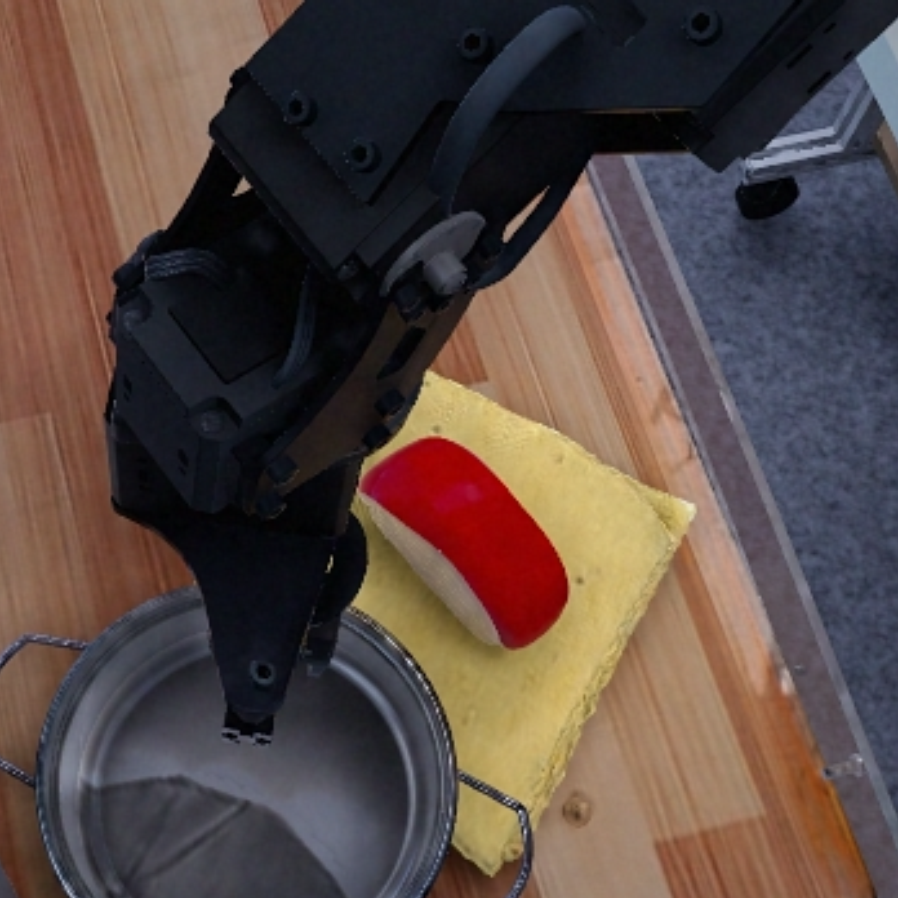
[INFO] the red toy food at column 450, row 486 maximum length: 5.9cm
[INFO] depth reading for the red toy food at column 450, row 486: 42.9cm
